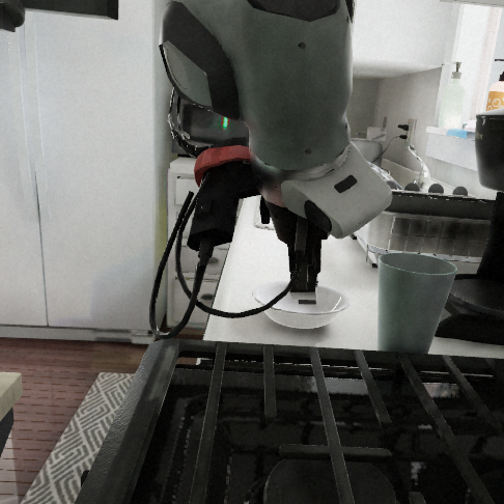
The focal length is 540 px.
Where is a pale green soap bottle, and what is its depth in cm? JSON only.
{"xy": [454, 114], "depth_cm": 169.8}
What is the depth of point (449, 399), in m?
0.588
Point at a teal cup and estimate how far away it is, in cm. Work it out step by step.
Location: (401, 314)
Endpoints: (377, 300), (444, 305)
Size in pixels = sqrt((444 - 377)**2 + (305 - 300)**2) = 67 px
Actual size ~ 7.5 cm
Depth = focal length * actual size / size in pixels = 540 * 7.5 / 67 = 60.4 cm
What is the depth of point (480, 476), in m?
0.514
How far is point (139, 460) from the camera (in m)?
0.392
